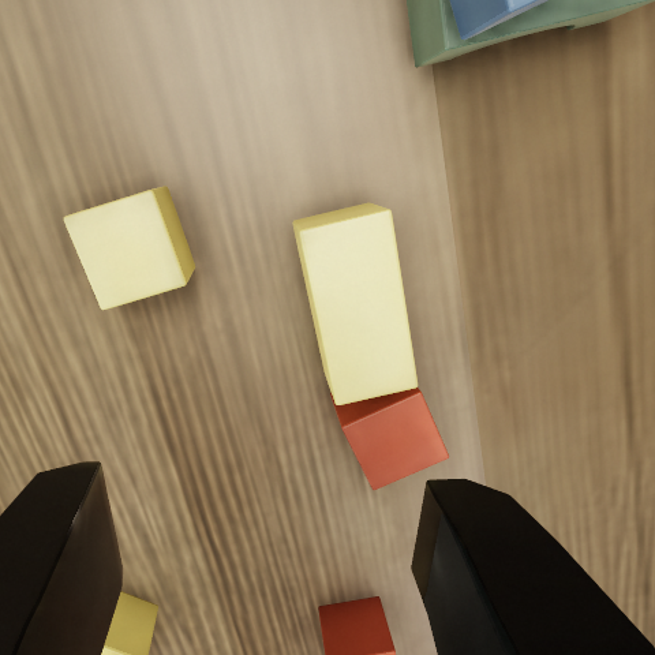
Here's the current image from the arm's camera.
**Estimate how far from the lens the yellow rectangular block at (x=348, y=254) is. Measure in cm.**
15.3cm

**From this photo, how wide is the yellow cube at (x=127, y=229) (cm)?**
3.4cm

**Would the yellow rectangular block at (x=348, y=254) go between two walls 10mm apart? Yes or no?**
No

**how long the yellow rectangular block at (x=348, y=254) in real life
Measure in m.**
0.062m

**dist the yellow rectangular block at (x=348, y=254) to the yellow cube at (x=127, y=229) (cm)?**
6.6cm

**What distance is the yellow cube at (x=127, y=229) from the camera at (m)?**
0.148m

